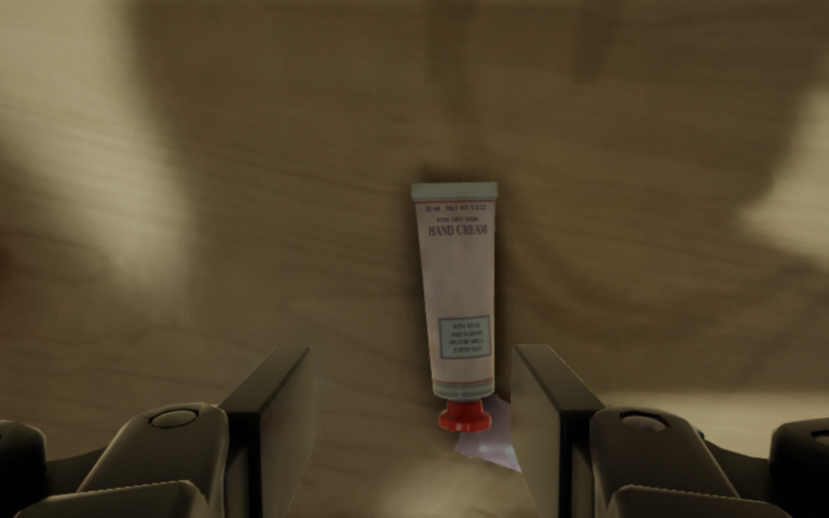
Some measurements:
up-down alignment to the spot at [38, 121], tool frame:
Up: 7 cm.
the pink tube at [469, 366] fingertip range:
6 cm.
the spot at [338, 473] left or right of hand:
Left.
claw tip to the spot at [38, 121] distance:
16 cm.
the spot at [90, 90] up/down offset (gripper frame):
Up: 8 cm.
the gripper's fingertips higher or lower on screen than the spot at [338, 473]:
Higher.
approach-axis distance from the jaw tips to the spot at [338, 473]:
7 cm.
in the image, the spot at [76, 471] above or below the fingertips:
Below.
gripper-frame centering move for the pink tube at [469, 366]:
Right: 2 cm, then down: 1 cm.
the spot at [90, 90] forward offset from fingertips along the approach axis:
7 cm.
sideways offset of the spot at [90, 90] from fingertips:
Left: 11 cm.
